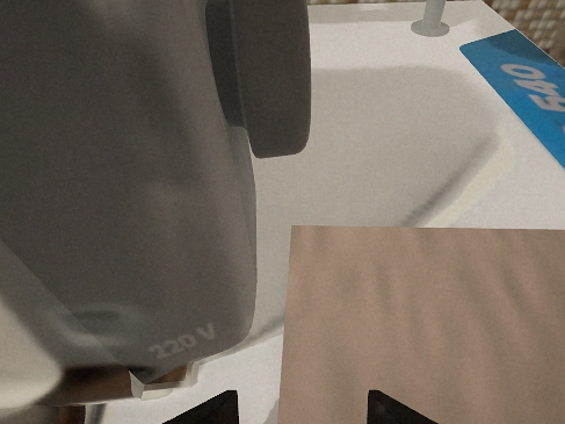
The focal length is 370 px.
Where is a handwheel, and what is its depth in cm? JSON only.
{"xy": [280, 51], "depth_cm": 9.3}
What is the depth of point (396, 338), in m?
0.130
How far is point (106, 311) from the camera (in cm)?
8.5
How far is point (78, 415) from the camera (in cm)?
11.4
